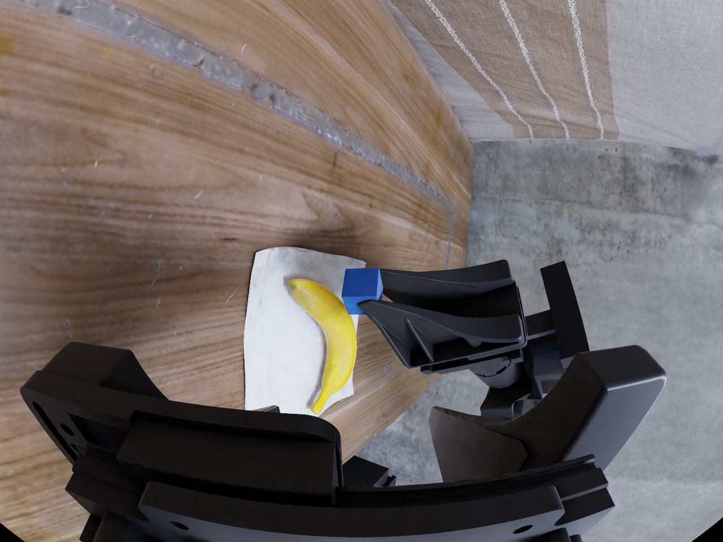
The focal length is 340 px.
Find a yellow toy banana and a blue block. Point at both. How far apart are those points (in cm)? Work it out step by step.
Yellow toy banana: at (339, 355), depth ≈ 37.8 cm
Blue block: at (370, 284), depth ≈ 24.1 cm
Gap in the image plane ≈ 9.3 cm
Depth gap = 37.8 − 24.1 = 13.7 cm
Straight-line distance = √(gap in the image plane² + depth gap²) = √(9.3² + 13.7²) = 16.6 cm
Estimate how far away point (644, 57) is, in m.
0.367
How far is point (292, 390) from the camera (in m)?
0.352
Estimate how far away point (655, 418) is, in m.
0.713
